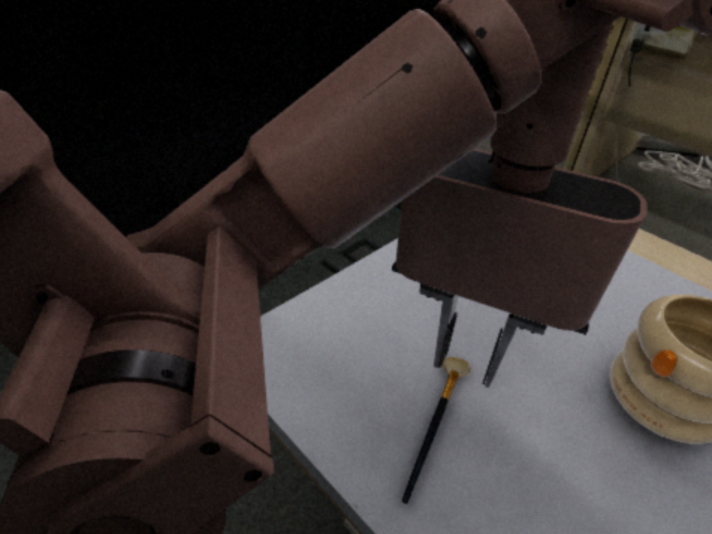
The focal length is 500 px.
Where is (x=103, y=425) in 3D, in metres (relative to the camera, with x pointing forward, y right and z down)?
(0.143, -0.073, 0.046)

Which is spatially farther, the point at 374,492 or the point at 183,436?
the point at 374,492

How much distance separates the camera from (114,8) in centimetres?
113.7

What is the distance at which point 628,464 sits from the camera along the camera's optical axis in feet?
1.431

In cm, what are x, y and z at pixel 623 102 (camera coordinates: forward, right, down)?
(177.5, 93.6, -57.9)

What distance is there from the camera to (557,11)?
0.216 m

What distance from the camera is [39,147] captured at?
15.3cm

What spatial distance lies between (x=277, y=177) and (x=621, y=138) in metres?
2.267

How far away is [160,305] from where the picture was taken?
186 millimetres

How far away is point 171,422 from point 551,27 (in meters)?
0.219

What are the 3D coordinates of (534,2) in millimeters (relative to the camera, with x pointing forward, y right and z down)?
(210, 75, -111)

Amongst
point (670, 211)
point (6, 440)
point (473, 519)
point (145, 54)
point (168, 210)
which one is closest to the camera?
point (6, 440)

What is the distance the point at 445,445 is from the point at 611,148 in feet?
6.581

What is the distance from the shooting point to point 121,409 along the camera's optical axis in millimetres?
149

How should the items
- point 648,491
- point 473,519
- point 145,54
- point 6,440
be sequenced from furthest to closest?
1. point 145,54
2. point 648,491
3. point 473,519
4. point 6,440

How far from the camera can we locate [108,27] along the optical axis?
45.58 inches

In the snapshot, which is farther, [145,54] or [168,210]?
[168,210]

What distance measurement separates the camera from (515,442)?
1.463ft

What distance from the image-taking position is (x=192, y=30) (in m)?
1.264

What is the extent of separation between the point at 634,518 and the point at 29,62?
1.400 m

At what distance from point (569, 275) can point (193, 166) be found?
134.4 cm

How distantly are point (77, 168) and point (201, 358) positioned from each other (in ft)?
4.640

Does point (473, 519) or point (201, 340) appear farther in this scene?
point (473, 519)
